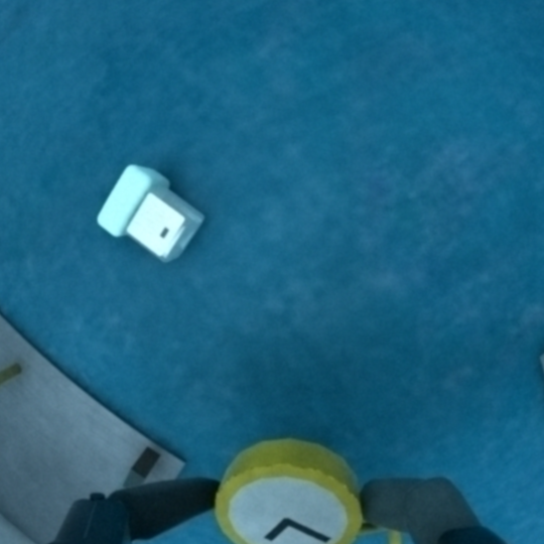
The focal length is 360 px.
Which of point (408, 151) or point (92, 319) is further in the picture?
point (92, 319)

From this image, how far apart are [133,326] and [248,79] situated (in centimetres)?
11.2

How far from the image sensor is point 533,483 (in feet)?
0.426

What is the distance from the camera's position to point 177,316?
5.60 inches

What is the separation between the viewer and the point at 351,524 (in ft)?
0.287

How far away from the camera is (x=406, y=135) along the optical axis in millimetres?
122

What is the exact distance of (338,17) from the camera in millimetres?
119

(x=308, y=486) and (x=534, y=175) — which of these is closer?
(x=308, y=486)

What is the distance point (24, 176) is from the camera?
146mm

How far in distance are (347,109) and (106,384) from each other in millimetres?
159

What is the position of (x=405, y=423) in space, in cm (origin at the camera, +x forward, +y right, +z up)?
(13.5, 5.7, -6.5)

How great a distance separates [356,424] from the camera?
5.43 inches

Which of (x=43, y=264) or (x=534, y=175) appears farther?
(x=43, y=264)

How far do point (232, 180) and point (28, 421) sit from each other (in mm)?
175

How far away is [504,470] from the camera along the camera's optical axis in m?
0.131

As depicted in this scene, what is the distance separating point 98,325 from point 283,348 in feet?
0.279

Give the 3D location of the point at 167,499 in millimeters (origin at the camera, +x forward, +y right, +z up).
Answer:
(83, -31, -62)
